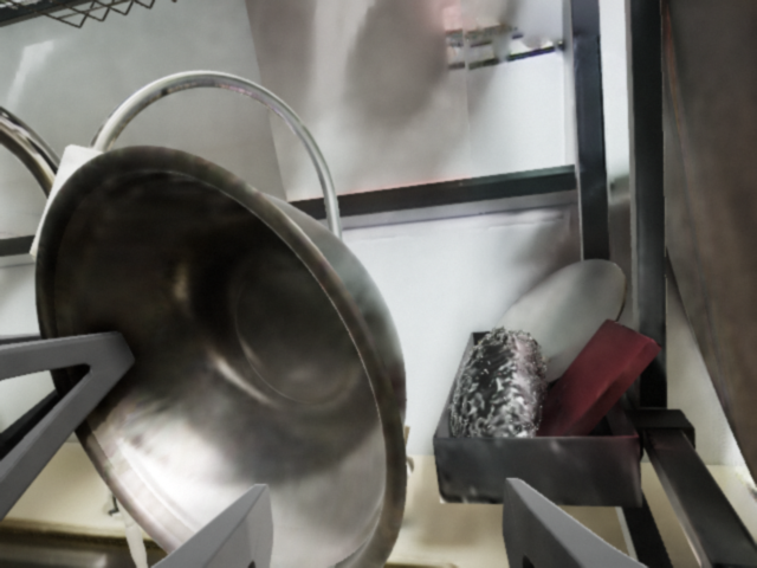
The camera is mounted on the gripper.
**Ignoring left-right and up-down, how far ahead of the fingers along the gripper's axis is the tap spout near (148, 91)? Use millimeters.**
I'd say 184 mm.

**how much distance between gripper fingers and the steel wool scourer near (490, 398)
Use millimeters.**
Around 171 mm to the steel wool scourer near (490, 398).

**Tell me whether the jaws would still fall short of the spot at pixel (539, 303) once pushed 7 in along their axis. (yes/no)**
Yes

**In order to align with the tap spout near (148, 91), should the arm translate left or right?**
Left, judging by the image.

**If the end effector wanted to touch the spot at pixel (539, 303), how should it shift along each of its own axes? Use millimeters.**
Measured from the fingertips in the gripper frame, the spot at pixel (539, 303) lies 125 mm right, 56 mm down and 279 mm forward.

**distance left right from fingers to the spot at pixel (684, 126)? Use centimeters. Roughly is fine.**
My estimate is 15 cm right.

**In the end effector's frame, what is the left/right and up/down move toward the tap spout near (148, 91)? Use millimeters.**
Aligning the claw with the tap spout near (148, 91) in the tool frame takes 117 mm left and 93 mm up.

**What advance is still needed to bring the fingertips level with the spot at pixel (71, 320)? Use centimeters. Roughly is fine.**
It's 9 cm.

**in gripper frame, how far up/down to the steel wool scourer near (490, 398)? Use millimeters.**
The up/down move of the end effector in its own frame that lines it up with the steel wool scourer near (490, 398) is 62 mm down.

